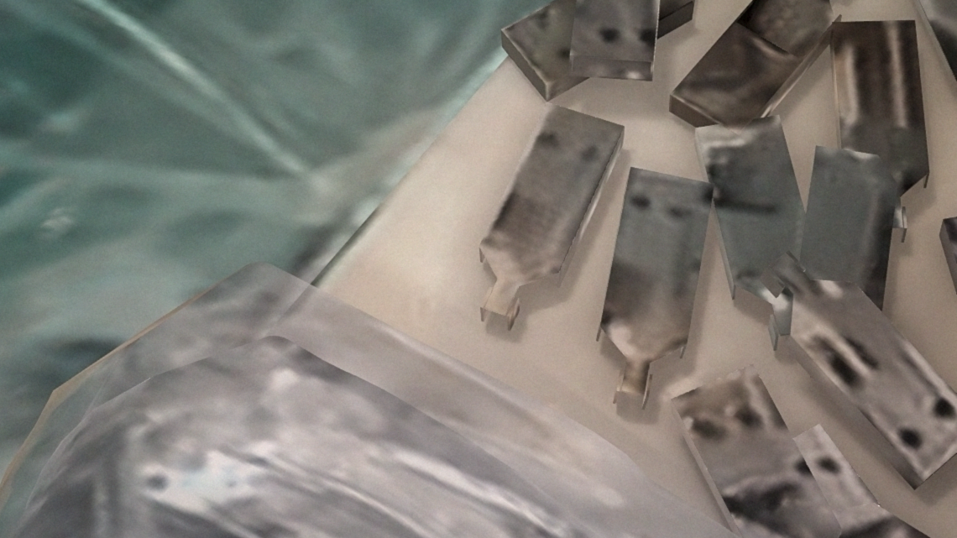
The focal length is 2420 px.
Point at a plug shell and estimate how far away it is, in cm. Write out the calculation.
Location: (885, 101)
Edge pixels: (836, 135), (925, 126)
Size in pixels = √((925 − 836)² + (135 − 126)²) = 89 px
Real size ≈ 1.2 cm
Depth = focal length × real size ÷ size in pixels = 2420 × 1.2 ÷ 89 = 32.6 cm
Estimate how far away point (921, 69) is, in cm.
35.5
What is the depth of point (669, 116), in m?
0.354
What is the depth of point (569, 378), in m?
0.335
